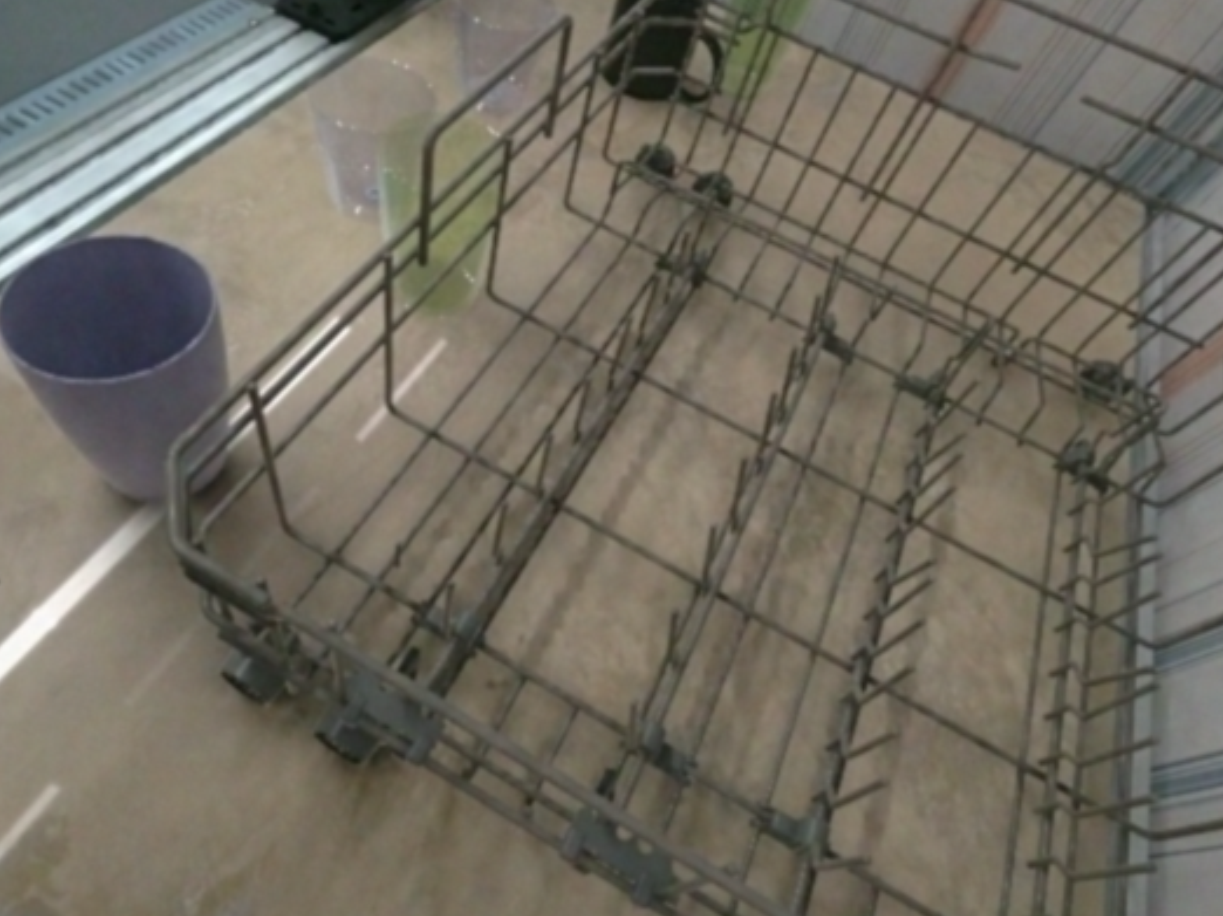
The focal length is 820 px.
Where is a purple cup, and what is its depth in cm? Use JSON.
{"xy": [132, 371], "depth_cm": 44.2}
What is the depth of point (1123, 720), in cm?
50.4
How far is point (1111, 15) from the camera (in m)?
0.798
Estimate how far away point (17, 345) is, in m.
0.359
